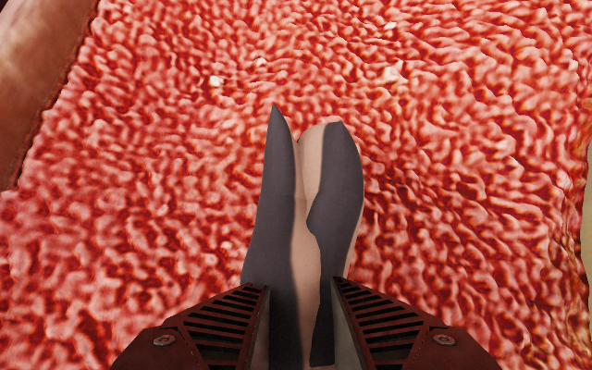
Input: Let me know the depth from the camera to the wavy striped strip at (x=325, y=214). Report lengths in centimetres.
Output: 13.5
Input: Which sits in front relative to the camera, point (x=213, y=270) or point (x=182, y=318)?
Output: point (x=182, y=318)
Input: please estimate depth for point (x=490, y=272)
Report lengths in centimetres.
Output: 19.7
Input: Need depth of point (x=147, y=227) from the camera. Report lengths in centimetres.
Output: 21.3
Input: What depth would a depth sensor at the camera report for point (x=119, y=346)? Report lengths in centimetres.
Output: 17.8
